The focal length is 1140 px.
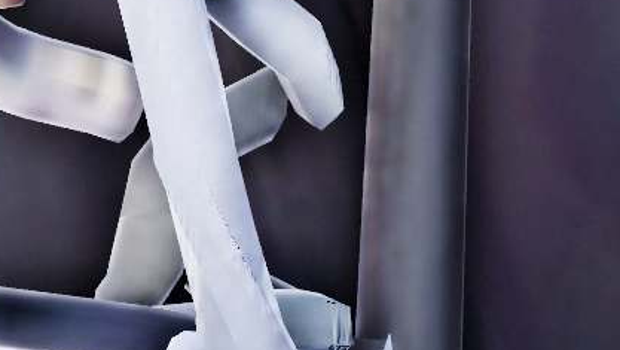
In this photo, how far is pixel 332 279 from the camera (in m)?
0.14

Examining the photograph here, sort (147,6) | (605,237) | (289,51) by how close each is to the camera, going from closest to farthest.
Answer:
(147,6), (289,51), (605,237)

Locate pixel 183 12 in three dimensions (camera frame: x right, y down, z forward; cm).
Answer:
(-1.1, -1.4, 9.6)

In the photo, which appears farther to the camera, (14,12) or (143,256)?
(14,12)

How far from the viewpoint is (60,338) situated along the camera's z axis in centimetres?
12.0

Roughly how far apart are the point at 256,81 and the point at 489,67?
0.114ft

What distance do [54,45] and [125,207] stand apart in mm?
20

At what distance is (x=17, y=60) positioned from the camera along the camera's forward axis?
0.12 metres

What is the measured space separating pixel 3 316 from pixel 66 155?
0.106 feet

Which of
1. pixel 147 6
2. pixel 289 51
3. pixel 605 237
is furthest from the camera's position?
pixel 605 237

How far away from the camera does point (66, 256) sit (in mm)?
142

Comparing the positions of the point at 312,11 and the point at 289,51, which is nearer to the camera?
the point at 289,51

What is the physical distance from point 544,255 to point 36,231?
64mm

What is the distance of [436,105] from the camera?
13.4 centimetres

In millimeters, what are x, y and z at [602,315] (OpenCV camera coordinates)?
(36, 17, 139)

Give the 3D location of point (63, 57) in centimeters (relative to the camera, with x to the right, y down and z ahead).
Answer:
(-2.7, -1.3, 12.7)

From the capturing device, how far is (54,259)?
0.14 metres

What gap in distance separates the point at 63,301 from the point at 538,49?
0.07 metres

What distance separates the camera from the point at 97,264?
0.14m

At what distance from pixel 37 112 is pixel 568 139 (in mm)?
66

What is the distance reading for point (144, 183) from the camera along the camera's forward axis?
5.16 inches

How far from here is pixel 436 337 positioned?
0.415 ft
